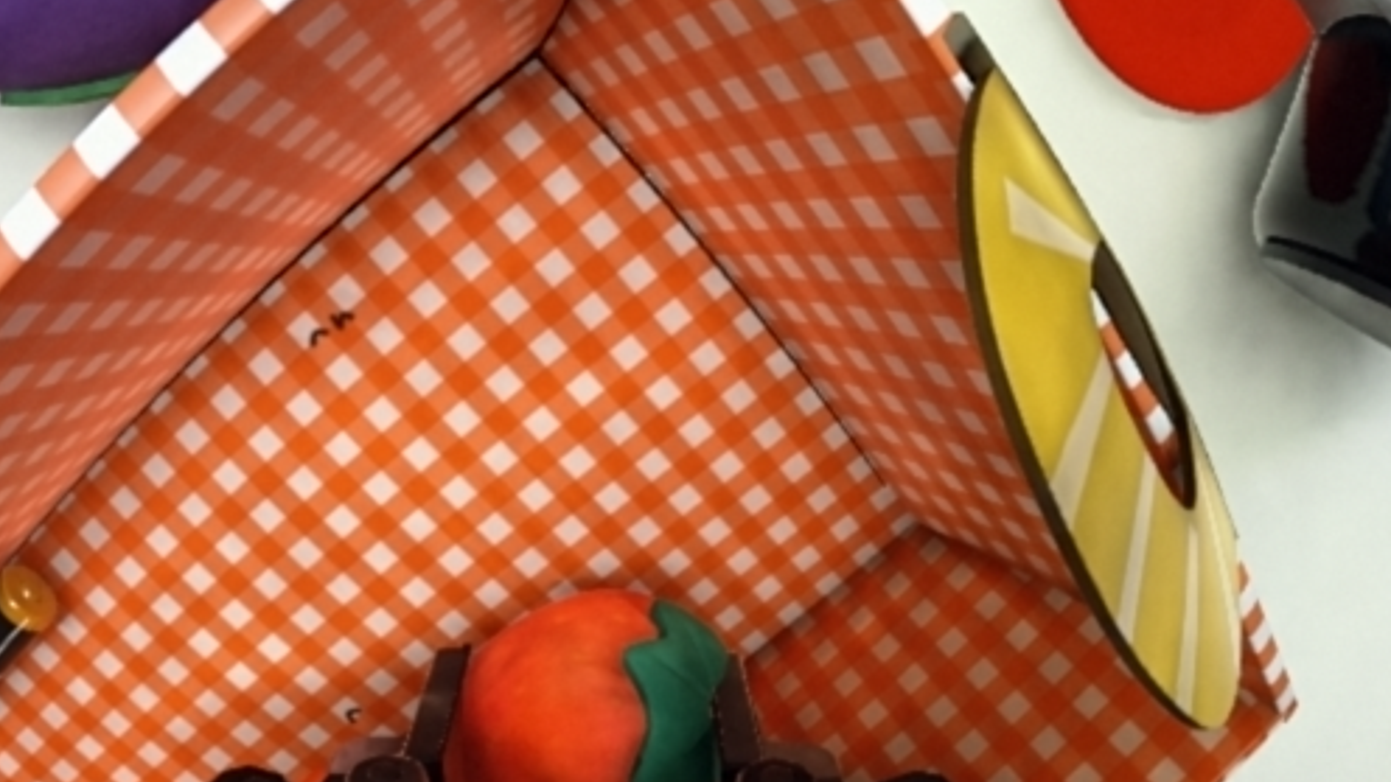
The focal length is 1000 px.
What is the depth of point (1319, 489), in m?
0.26
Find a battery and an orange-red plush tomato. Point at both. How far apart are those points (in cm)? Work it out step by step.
Battery: pixel (9, 609), depth ≈ 16.4 cm
Orange-red plush tomato: pixel (607, 707), depth ≈ 15.0 cm
Difference in the image plane ≈ 11.6 cm
Depth difference = 16.4 − 15.0 = 1.4 cm
Straight-line distance = √(difference in the image plane² + depth difference²) = √(11.6² + 1.4²) = 11.7 cm
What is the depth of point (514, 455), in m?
0.19
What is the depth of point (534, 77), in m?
0.17
